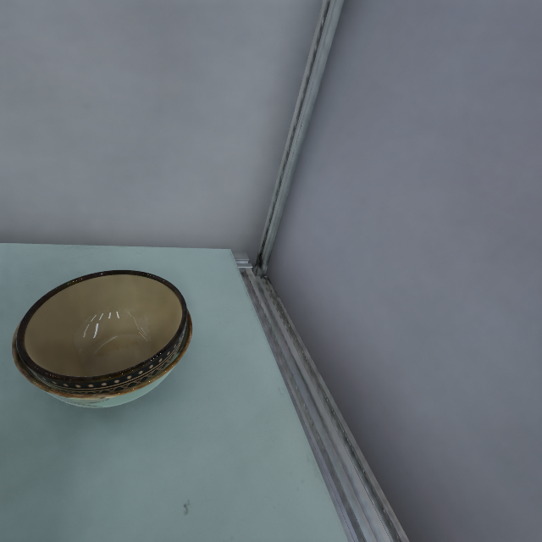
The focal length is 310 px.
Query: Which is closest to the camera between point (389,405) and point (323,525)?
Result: Point (323,525)
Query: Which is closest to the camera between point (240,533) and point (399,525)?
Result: Point (240,533)
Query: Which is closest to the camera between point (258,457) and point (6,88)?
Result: Point (258,457)
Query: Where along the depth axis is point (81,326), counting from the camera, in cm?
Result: 26.7 cm
